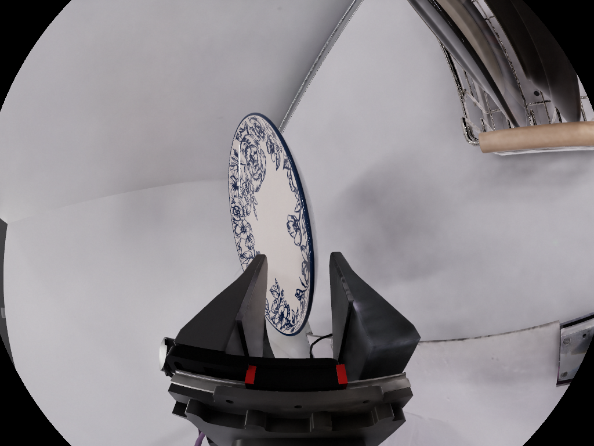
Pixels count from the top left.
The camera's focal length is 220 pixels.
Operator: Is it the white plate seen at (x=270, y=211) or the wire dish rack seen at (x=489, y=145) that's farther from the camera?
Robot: In this photo, of the white plate seen at (x=270, y=211) and the wire dish rack seen at (x=489, y=145), the more distant one is the white plate.
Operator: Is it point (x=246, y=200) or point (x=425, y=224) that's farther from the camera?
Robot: In this photo, of point (x=246, y=200) and point (x=425, y=224), the more distant one is point (x=425, y=224).
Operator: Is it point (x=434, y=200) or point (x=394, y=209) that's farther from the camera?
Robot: In this photo, of point (x=434, y=200) and point (x=394, y=209), the more distant one is point (x=394, y=209).
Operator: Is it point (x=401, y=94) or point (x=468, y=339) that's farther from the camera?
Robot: In this photo, of point (x=401, y=94) and point (x=468, y=339), the more distant one is point (x=401, y=94).
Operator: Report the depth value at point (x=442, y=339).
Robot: Point (x=442, y=339) appears at a camera distance of 31.0 centimetres.
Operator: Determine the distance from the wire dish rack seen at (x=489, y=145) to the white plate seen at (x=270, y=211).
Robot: The distance of the wire dish rack seen at (x=489, y=145) from the white plate seen at (x=270, y=211) is about 19.5 centimetres.
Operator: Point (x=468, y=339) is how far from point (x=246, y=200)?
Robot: Measured in 3D, the distance from point (x=246, y=200) to point (x=468, y=339) is 43.1 centimetres.
